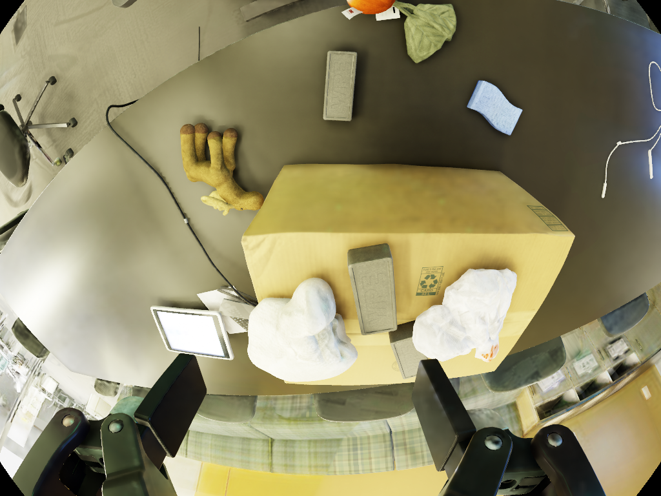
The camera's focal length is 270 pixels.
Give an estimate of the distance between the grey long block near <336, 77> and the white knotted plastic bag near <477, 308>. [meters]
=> around 0.41 meters
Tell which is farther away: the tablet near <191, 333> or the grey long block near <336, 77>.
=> the tablet
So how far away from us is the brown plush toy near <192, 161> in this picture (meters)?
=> around 0.47 meters
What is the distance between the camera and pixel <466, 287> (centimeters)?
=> around 29 centimeters
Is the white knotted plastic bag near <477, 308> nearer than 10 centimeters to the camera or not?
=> nope
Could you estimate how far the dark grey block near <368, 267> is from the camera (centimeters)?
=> around 29 centimeters
